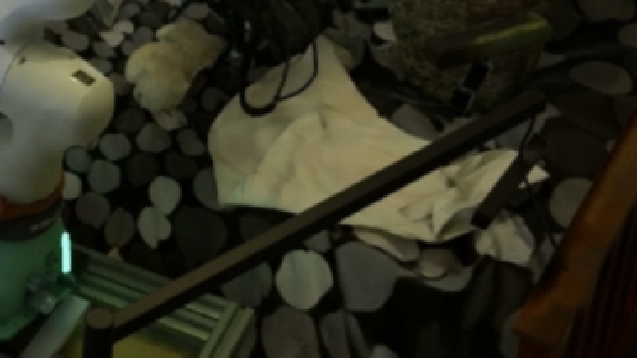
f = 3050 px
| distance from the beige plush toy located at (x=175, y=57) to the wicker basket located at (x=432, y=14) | 39 cm |
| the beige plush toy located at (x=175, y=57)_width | 9 cm |
